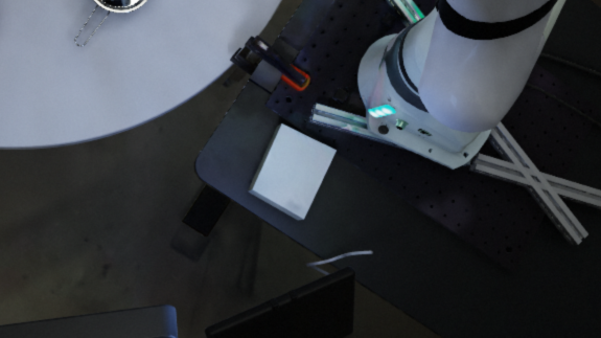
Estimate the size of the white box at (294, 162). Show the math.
Physical span ~ 11.0 cm
Endpoints: (273, 207), (308, 136)
Span in pixels = sqrt((308 - 273)**2 + (207 - 136)**2) = 79 px
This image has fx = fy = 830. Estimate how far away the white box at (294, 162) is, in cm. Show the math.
Distance = focal length * physical span / span in pixels = 830 * 11.0 / 79 = 115.6 cm
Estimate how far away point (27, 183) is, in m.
1.909
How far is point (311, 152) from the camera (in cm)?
118.9
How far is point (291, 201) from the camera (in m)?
1.166
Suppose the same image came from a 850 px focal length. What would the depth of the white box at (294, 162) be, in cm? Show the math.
Distance = focal length * physical span / span in pixels = 850 * 11.0 / 79 = 118.4 cm
